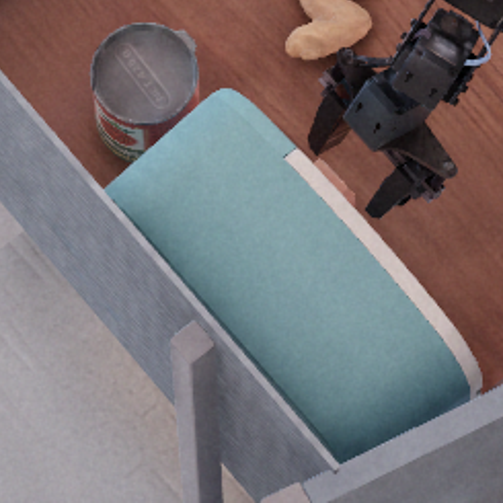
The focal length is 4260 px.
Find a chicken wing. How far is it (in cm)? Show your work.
Position in the image: (329, 7)
Edge pixels: (304, 9), (371, 19)
Apparent size = √((371 − 304)² + (19 − 9)²) = 68 px
True size ≈ 4.2 cm
Depth = focal length × true size ÷ apparent size = 4260 × 4.2 ÷ 68 = 263.1 cm
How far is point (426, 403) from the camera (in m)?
2.430
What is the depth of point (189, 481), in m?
2.688
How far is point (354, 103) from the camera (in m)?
2.463
